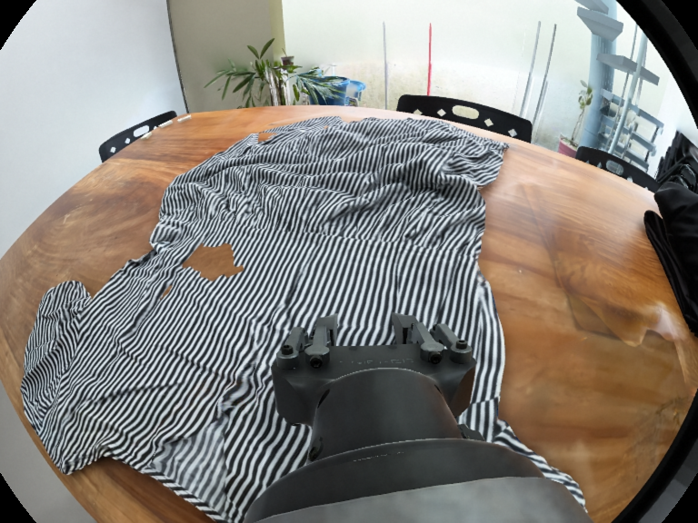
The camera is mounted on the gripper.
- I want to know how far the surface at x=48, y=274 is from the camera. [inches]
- 11.1 inches
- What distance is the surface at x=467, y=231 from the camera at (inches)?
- 11.8 inches
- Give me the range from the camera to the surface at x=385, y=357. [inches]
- 4.9 inches
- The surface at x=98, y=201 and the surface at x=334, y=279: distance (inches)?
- 22.4 inches
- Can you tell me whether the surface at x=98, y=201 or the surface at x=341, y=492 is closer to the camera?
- the surface at x=341, y=492
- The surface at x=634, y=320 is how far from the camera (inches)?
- 8.5 inches
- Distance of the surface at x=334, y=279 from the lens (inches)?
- 10.9 inches
